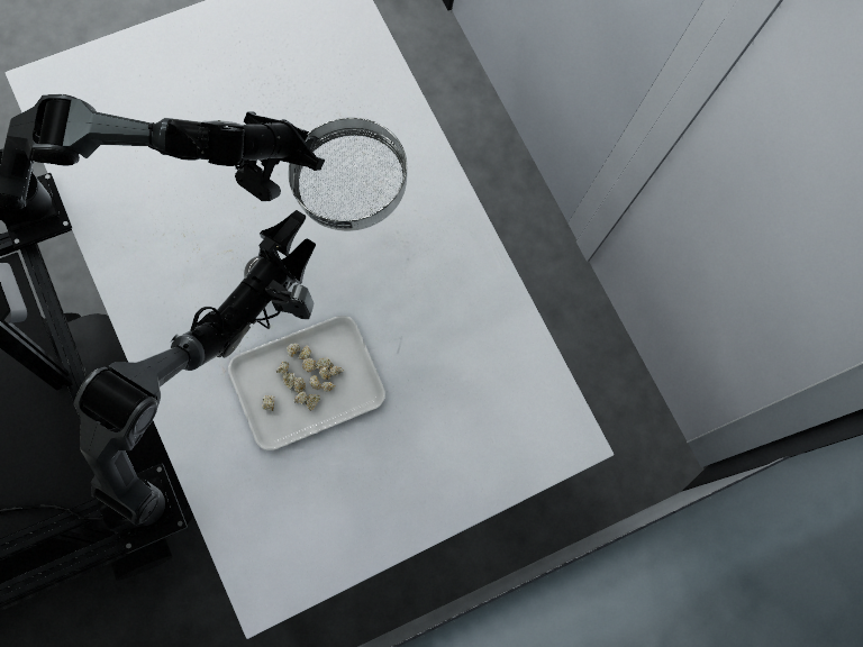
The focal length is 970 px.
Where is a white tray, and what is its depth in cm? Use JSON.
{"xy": [359, 392], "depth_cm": 184.1}
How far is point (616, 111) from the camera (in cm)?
224.5
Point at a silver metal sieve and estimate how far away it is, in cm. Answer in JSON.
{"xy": [363, 124], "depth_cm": 170.9}
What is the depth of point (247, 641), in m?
2.410
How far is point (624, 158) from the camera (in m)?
2.304
